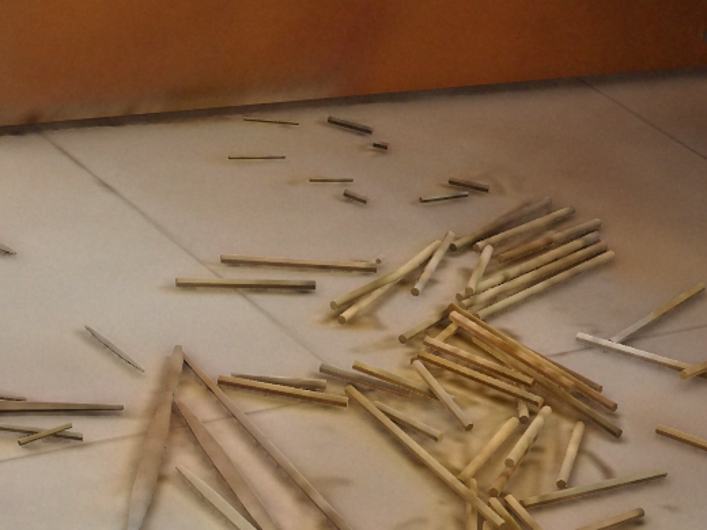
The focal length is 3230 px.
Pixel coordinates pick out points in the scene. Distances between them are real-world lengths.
line length point 662,387 to point 397,108 - 1.6 feet
line length point 260,283 to point 415,352 - 0.4 feet
line length point 89,246 to point 89,226 - 0.1 feet
point 260,283 distance from viewpoint - 7.5 feet
